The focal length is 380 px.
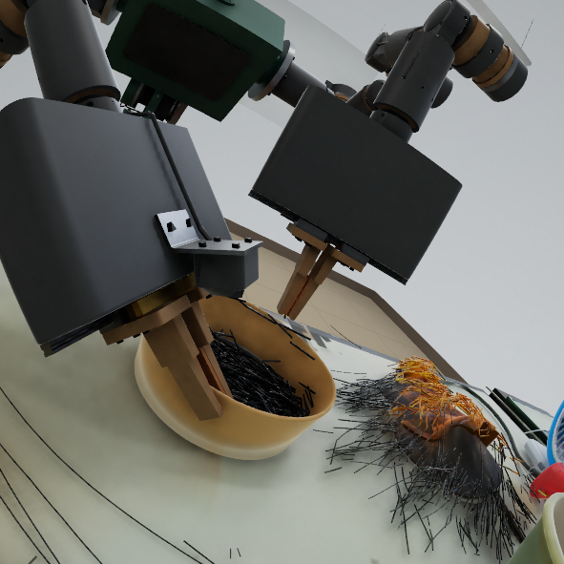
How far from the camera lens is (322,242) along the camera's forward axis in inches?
10.62

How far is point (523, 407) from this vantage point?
0.800m

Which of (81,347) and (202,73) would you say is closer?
(81,347)

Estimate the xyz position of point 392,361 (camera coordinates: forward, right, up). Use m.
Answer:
(0.564, 0.173, -0.123)

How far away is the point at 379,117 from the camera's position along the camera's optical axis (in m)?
0.259

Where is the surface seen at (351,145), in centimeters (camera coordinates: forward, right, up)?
(25.0, 5.0, 9.5)

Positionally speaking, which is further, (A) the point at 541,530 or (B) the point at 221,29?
(B) the point at 221,29

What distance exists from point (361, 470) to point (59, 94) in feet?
1.054

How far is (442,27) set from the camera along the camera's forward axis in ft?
0.778

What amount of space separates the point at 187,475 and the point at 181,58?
75.2 cm

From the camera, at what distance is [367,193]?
260 millimetres

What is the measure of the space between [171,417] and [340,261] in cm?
16.7

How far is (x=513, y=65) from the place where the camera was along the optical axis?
249 millimetres

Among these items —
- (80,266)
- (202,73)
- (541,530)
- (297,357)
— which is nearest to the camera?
(80,266)

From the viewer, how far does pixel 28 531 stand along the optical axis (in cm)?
10.3

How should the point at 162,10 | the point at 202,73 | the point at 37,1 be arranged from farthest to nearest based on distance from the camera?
the point at 202,73
the point at 162,10
the point at 37,1

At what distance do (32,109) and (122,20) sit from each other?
68.1cm

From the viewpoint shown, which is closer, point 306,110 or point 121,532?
point 121,532

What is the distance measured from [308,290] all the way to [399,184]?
10.5cm

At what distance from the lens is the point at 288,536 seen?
0.177 metres

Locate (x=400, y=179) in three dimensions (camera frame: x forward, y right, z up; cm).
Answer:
(25.9, 8.7, 7.4)

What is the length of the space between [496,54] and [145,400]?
1.235 ft

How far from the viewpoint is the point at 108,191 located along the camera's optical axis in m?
0.137
